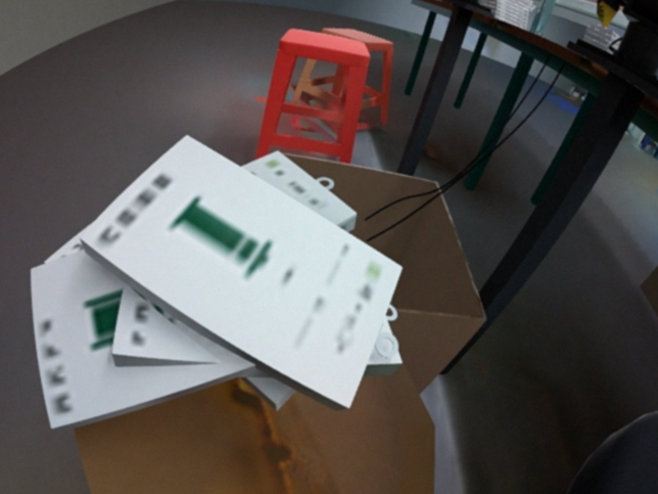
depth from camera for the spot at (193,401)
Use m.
around 0.187 meters
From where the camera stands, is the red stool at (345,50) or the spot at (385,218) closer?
the spot at (385,218)
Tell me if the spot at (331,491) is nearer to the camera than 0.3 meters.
yes
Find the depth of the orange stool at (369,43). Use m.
around 1.382 meters
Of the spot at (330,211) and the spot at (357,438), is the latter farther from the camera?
yes
